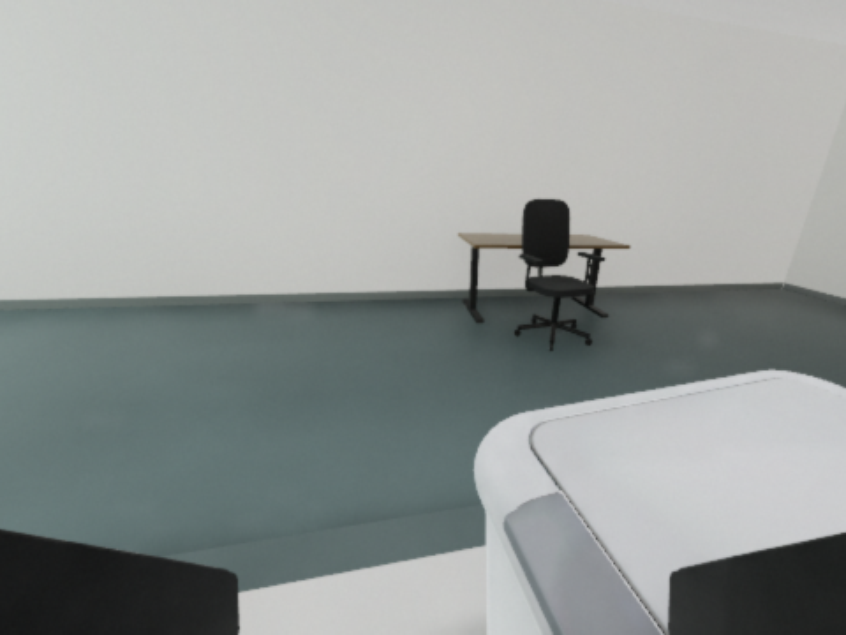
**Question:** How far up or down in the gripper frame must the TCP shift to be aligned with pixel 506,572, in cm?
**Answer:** For the arm to point straight at pixel 506,572, its up/down shift in the end effector's frame is 5.6 cm down.

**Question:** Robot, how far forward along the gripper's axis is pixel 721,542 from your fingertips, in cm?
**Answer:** Along where the gripper points, the separation between its tips and pixel 721,542 is 5.3 cm.

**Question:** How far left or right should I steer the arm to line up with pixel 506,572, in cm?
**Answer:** For the fingers to line up with pixel 506,572, the hand should shift 1.6 cm to the right.

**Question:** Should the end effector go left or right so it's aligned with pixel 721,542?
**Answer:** For alignment with pixel 721,542, the direction of travel is right.

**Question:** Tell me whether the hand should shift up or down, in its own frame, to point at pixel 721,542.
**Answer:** In the end effector's frame, the vertical direction toward pixel 721,542 is down.

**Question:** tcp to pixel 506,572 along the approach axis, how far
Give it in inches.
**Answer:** The remaining forward travel before the fingers are even with pixel 506,572 is 3.1 in.

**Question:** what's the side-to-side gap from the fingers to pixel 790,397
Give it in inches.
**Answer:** Measured left/right from the fingertips, pixel 790,397 sits 7.1 in to the right.

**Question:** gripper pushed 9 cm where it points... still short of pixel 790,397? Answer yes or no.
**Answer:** yes

